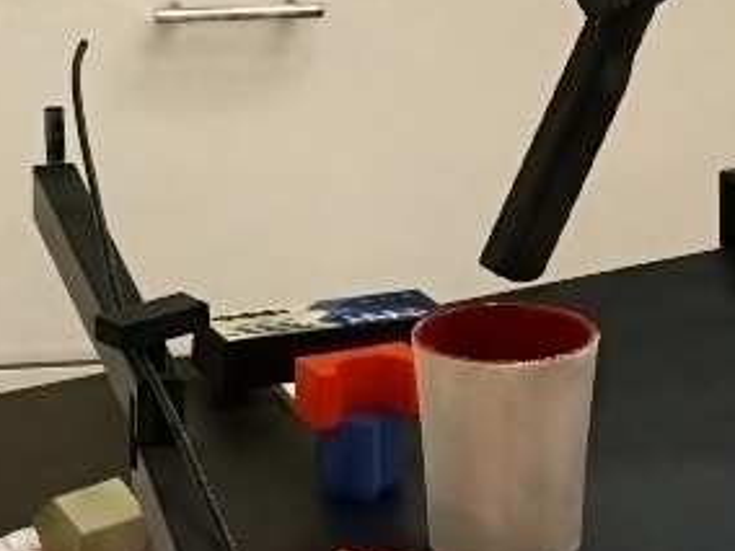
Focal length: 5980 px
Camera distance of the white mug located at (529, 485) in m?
2.9

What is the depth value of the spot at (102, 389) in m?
3.1

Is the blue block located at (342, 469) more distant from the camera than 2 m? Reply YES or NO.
YES.

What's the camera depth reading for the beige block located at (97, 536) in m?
2.9

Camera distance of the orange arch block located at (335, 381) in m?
3.0

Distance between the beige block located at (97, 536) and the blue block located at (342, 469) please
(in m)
0.2

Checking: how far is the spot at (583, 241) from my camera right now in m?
4.6

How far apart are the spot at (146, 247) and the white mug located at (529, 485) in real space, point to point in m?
1.7

